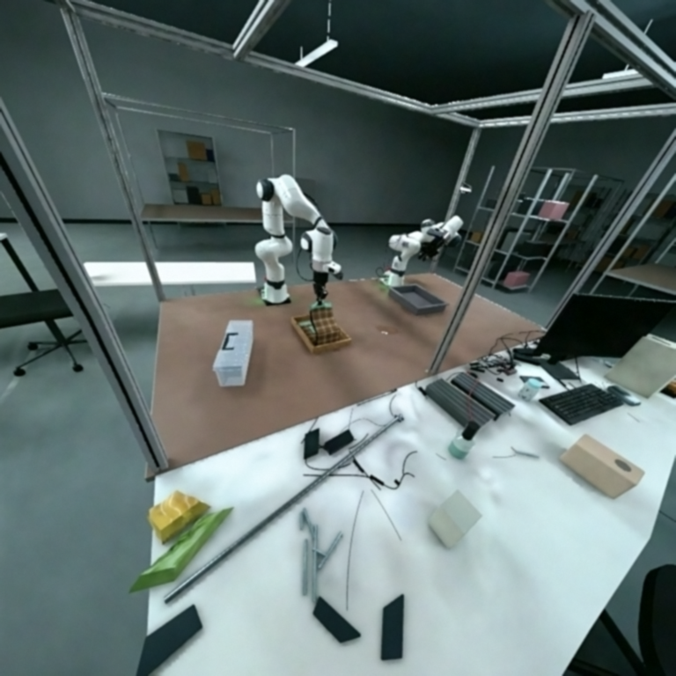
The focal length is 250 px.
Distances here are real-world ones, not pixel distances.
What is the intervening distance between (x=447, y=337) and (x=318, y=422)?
0.692 m

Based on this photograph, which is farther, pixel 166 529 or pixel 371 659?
pixel 166 529

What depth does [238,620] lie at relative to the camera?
0.530 m

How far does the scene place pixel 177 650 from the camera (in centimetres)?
48.6

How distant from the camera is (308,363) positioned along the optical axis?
1.222m

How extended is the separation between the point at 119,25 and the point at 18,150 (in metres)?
1.197

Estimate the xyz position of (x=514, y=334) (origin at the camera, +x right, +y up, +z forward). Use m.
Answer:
(1.201, 0.027, 1.695)

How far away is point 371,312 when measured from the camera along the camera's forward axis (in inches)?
68.74

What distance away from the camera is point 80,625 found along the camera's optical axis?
37.17 inches

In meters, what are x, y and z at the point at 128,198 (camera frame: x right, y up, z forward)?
(-1.056, 0.702, 1.253)

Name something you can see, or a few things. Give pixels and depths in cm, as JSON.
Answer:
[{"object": "office chair", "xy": [47, 312], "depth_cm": 174.4}, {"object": "tissue box", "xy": [622, 477], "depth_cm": 79.1}, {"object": "green package", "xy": [187, 540], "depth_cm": 60.1}, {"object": "black block", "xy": [396, 619], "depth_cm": 55.0}, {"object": "yellow package", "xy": [169, 519], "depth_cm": 62.7}, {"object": "screen", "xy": [587, 336], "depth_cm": 122.1}]

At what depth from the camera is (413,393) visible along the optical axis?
1.143 m

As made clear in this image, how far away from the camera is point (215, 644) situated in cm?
50.1

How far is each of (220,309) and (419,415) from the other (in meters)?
1.300

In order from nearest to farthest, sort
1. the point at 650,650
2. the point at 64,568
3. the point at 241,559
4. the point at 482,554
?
the point at 241,559, the point at 482,554, the point at 650,650, the point at 64,568

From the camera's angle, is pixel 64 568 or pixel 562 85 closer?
pixel 562 85

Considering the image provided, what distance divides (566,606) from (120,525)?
1.729 m

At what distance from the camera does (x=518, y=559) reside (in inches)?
26.29
